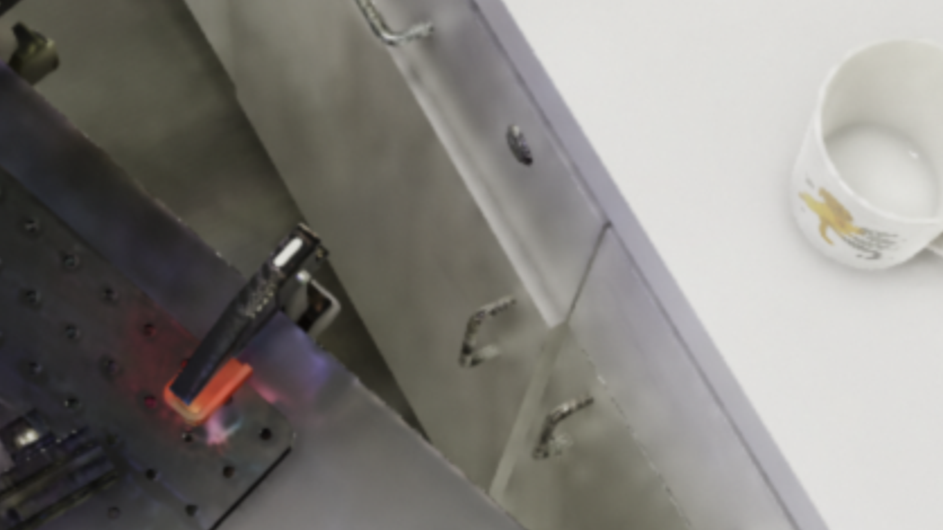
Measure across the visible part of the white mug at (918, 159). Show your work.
Real span ~ 10.5 cm
Edges: (911, 256), (927, 38)
Span in pixels = sqrt((927 - 911)**2 + (256 - 38)**2) = 219 px
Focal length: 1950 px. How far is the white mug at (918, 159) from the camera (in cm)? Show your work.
Distance = focal length * real span / span in pixels = 1950 * 10.5 / 219 = 93.5 cm
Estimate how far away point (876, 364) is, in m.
0.972
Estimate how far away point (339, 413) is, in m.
0.970
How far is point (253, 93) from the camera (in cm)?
166.4
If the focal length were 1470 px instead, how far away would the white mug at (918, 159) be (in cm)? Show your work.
Distance = focal length * real span / span in pixels = 1470 * 10.5 / 219 = 70.5 cm
